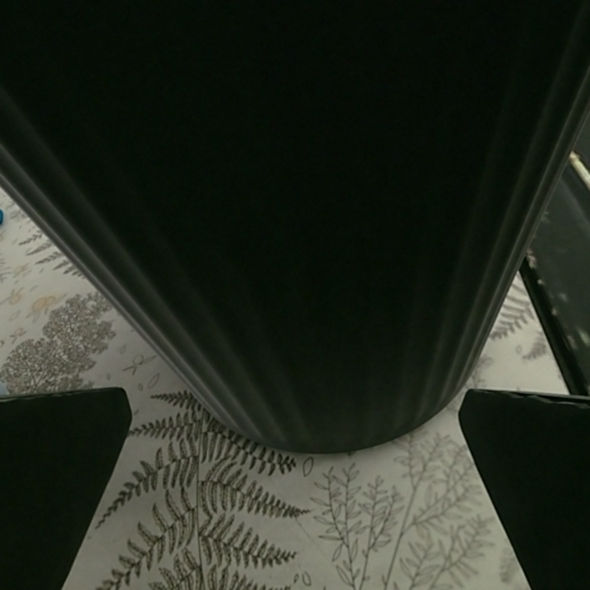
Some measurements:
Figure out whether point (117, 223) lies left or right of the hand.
I'd say left.

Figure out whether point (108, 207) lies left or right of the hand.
I'd say left.

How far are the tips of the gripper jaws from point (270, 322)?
My estimate: 18 mm.

